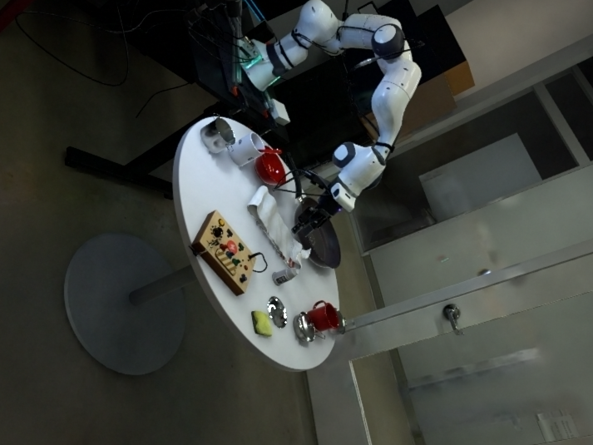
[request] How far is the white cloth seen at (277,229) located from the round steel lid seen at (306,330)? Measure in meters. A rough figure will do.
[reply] 0.4 meters
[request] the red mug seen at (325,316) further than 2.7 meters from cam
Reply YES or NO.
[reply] NO
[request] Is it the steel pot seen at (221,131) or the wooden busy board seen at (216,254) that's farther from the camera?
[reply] The steel pot
